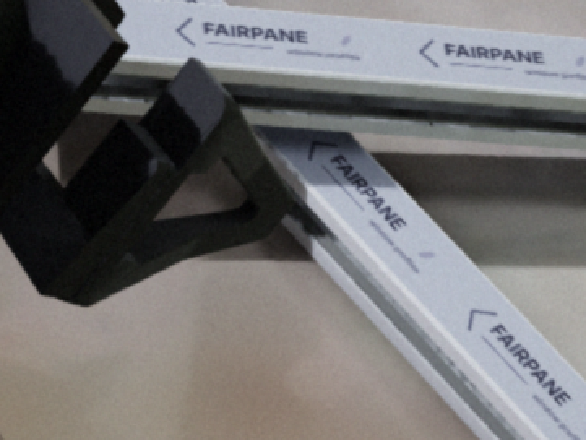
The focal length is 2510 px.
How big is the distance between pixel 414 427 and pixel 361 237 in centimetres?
7.6

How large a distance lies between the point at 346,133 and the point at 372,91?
0.126ft

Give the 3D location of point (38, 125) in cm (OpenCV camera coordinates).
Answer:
(-6.2, -2.3, 60.7)

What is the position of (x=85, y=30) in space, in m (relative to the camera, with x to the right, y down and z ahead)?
(-0.050, -0.046, 0.605)

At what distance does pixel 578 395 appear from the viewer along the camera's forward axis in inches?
36.98

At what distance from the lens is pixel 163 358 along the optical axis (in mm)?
953

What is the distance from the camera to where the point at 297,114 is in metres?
0.971

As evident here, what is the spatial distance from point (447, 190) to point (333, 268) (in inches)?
2.88

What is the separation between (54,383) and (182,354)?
0.052 meters

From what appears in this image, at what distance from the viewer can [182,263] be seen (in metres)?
0.984

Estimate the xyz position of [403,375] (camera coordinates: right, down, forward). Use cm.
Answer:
(4.3, 6.0, 97.0)

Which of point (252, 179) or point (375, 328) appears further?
point (375, 328)

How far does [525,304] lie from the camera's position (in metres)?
1.004

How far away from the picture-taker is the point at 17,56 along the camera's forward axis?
2.024 ft

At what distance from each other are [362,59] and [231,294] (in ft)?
0.345

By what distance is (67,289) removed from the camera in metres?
0.623

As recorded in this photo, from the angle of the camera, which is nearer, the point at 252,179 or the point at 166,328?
the point at 252,179

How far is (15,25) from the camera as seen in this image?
61.7 centimetres

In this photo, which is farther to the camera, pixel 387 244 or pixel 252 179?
pixel 387 244

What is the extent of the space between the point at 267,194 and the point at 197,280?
0.314m

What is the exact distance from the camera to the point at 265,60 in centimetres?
95.3
